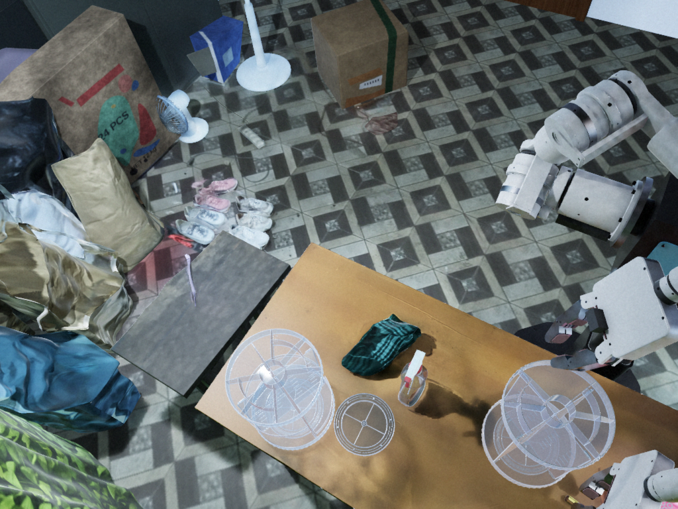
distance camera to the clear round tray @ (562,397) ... 1.10 m
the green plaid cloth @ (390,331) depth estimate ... 1.47 m
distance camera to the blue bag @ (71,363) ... 2.12 m
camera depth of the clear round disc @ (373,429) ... 1.39 m
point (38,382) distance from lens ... 2.04 m
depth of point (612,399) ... 1.39 m
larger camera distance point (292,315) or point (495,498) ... Point (292,315)
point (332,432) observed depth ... 1.40 m
